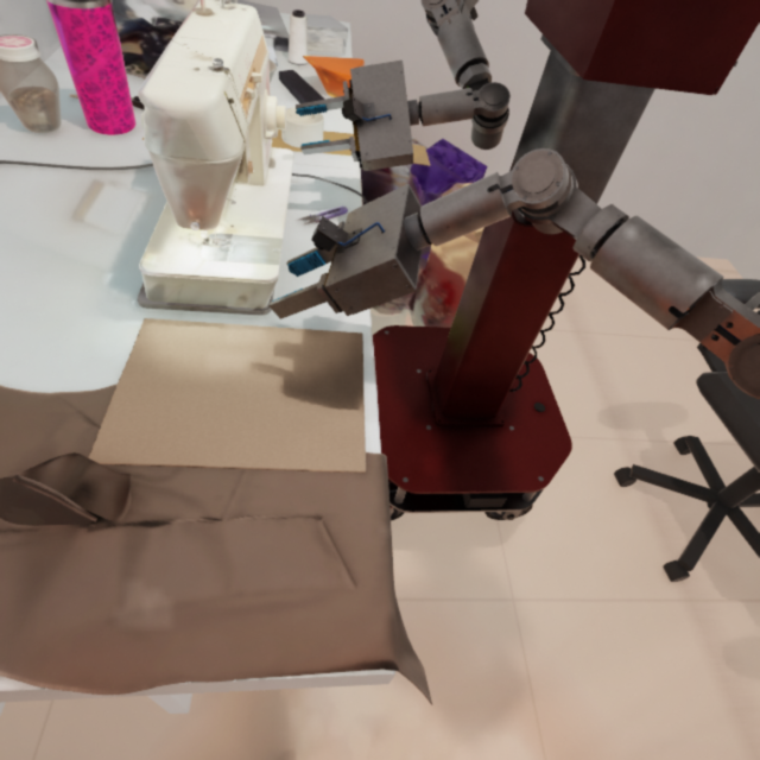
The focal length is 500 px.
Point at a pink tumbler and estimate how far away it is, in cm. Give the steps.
Position in the image: (100, 108)
Edges: (69, 70), (123, 59)
Apparent size = sqrt((123 - 69)^2 + (70 - 59)^2) = 55 px
True size: about 9.6 cm
Depth = focal length * true size / apparent size = 500 * 9.6 / 55 = 87.3 cm
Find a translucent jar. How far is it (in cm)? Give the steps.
Position in the image: (39, 97)
Edges: (28, 60), (32, 131)
Apparent size = sqrt((32 - 28)^2 + (131 - 60)^2) = 71 px
True size: about 12.2 cm
Depth = focal length * true size / apparent size = 500 * 12.2 / 71 = 85.9 cm
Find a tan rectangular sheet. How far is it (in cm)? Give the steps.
Position in the image: (208, 417)
Edges: (114, 391), (364, 399)
Apparent size = sqrt((364 - 114)^2 + (399 - 391)^2) = 250 px
True size: about 30.0 cm
Depth = focal length * true size / apparent size = 500 * 30.0 / 250 = 60.0 cm
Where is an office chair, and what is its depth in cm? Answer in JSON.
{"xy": [717, 381], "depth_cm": 121.0}
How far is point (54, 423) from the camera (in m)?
0.561
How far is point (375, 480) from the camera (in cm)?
56.9
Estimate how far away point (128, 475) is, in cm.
50.4
